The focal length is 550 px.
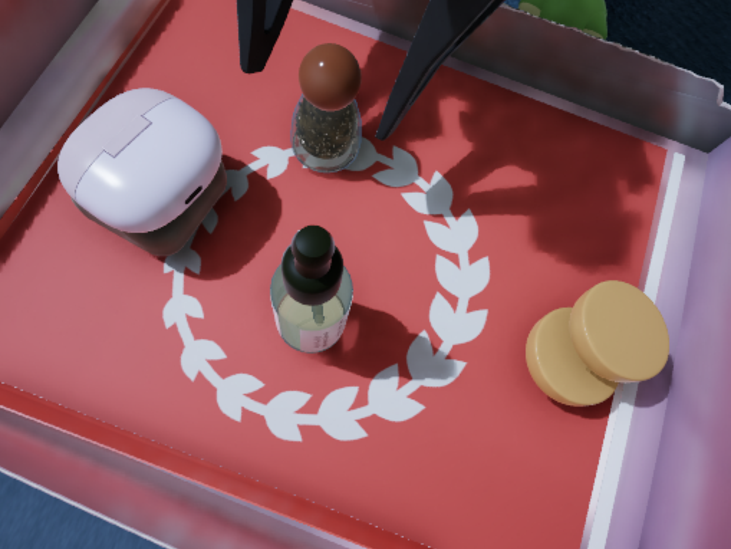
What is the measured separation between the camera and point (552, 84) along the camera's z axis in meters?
0.267

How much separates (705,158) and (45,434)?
306 millimetres

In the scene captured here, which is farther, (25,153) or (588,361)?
(25,153)

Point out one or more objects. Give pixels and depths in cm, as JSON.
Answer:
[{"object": "white earbud case", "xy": [161, 148], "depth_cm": 19.2}, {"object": "tan round lid", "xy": [612, 342], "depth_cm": 20.1}]

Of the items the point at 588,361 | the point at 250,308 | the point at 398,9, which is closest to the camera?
the point at 588,361

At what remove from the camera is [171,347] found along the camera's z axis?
0.707ft

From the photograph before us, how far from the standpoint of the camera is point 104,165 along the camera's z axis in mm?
188

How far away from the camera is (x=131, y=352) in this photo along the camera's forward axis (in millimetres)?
213

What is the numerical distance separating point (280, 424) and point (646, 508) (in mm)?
146

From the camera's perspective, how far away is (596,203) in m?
0.256

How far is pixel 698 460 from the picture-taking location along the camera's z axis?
0.656ft

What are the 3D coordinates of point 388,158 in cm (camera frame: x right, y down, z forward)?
(1.0, -5.3, 25.2)

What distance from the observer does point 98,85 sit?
0.816 feet

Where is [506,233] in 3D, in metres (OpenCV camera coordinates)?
(0.063, -0.018, 0.246)

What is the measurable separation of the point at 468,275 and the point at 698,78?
0.426ft

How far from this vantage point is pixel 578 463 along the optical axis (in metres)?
0.217

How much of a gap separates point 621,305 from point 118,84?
0.234 m

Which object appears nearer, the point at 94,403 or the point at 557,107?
the point at 94,403
